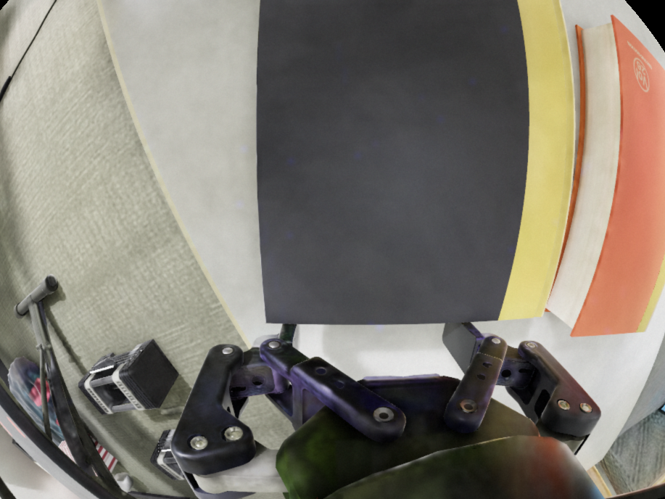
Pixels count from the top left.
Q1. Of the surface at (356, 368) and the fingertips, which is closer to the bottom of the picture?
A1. the surface at (356, 368)

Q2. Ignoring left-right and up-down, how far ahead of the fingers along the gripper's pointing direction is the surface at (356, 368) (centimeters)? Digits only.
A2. 1.6

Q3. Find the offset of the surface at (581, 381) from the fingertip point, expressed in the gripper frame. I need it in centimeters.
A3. 28.2 right / 11.2 down / 2.3 forward

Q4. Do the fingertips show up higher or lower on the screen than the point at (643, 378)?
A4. higher

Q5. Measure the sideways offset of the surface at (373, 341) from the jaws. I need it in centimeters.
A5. 0.6 right

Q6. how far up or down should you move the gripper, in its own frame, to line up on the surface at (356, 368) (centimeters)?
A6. 5.2 down

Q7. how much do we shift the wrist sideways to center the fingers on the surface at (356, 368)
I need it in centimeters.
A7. 0.5 left

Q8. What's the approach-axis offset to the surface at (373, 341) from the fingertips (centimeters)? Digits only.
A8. 1.4

